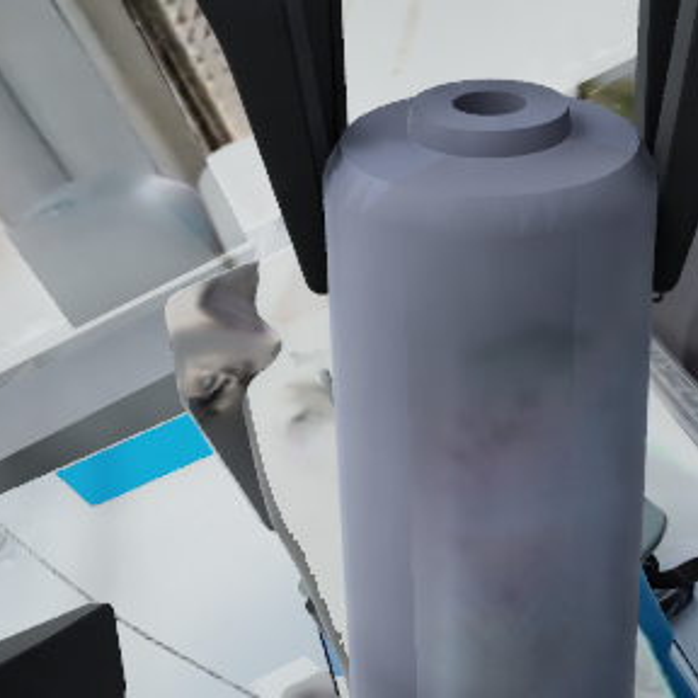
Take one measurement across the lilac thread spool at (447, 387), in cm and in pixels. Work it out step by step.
Actual span ≈ 4.1 cm
Opposite edges: (332, 387), (648, 387)
Span in the image = 648 − 332 = 316 px
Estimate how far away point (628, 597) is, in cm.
14.1
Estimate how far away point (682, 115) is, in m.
0.104
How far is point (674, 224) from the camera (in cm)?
11.3
